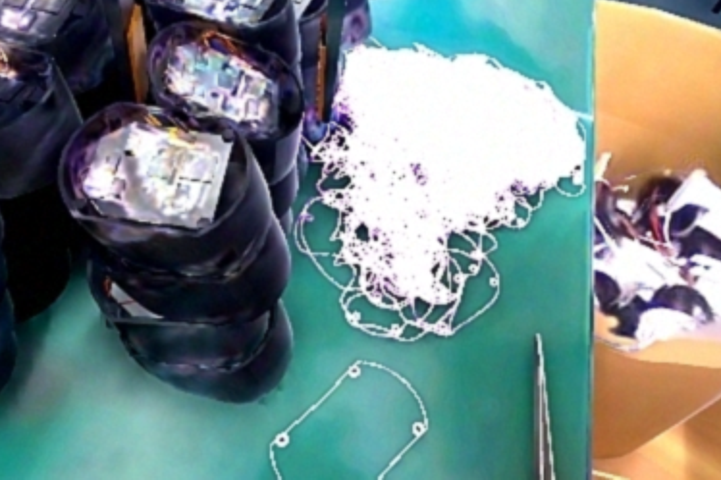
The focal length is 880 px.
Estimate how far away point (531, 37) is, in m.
0.765
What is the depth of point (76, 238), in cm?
50.3
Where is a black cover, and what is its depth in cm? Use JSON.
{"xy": [116, 186], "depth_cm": 37.4}
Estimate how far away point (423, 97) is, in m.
0.612
